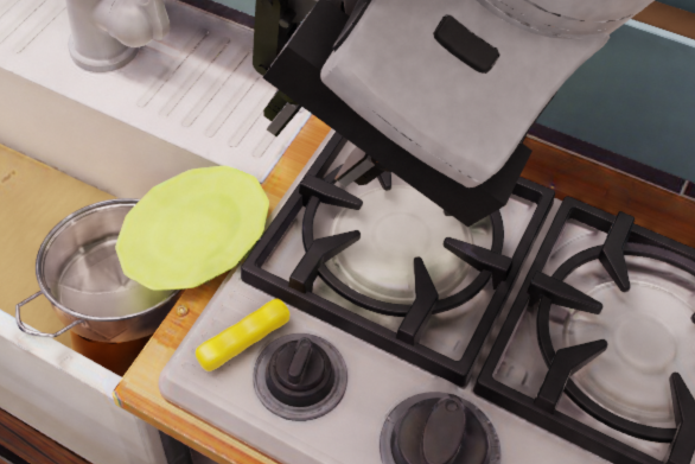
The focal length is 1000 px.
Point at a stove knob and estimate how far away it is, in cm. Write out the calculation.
Pixel: (306, 373)
Endpoints: (281, 346), (318, 402)
Size in the image = √((318 - 281)² + (402 - 346)²) = 67 px
True size ≈ 3.4 cm
Depth = focal length · true size / size in the image = 1000 · 3.4 / 67 = 50.7 cm
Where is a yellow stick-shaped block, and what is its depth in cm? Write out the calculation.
Pixel: (273, 311)
Endpoints: (199, 362), (285, 305)
Size in the image = √((285 - 199)² + (362 - 305)²) = 103 px
True size ≈ 5.5 cm
Depth = focal length · true size / size in the image = 1000 · 5.5 / 103 = 53.4 cm
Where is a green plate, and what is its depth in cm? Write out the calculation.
Pixel: (170, 253)
Endpoints: (121, 263), (264, 192)
Size in the image = √((264 - 121)² + (263 - 192)²) = 160 px
True size ≈ 9.5 cm
Depth = focal length · true size / size in the image = 1000 · 9.5 / 160 = 59.4 cm
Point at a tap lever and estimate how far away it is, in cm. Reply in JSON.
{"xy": [144, 26], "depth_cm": 64.9}
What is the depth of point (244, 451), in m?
0.512
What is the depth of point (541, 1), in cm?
30.5
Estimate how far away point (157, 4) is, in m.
0.640
